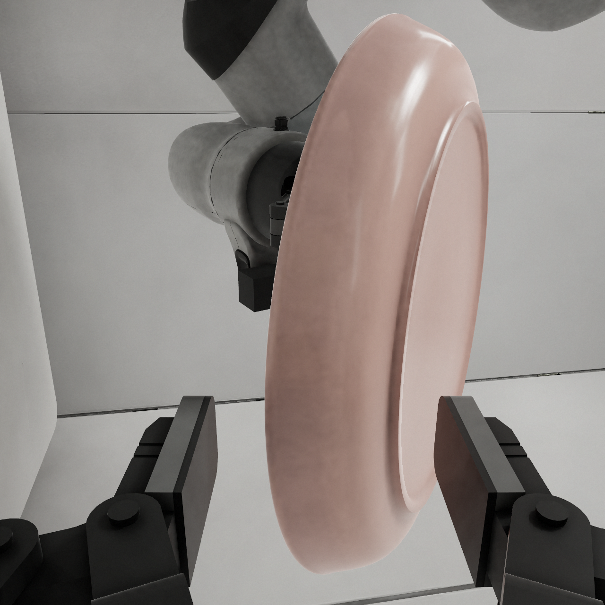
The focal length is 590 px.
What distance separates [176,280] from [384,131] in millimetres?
646

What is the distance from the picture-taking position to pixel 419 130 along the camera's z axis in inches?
6.01

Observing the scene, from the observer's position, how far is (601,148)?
2.603 feet

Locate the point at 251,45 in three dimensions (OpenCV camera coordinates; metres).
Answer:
(-0.038, -0.195, 0.445)

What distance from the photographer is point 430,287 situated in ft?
0.600

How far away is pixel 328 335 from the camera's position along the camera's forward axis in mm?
136

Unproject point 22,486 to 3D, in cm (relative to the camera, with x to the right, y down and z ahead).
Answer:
(-27.8, 18.3, 58.5)

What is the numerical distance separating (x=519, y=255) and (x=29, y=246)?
0.640 meters

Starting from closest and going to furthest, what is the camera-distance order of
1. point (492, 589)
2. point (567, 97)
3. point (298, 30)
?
1. point (298, 30)
2. point (492, 589)
3. point (567, 97)

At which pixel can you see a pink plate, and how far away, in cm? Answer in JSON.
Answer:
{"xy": [370, 145], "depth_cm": 14.2}

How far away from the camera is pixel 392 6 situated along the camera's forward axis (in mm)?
675

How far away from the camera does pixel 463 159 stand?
205 millimetres

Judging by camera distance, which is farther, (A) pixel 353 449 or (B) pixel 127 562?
(A) pixel 353 449

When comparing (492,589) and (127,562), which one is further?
(492,589)

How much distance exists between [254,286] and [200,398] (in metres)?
0.283

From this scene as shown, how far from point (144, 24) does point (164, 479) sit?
647mm

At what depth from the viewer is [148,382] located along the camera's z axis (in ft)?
2.672

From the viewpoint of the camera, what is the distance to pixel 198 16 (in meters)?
0.442
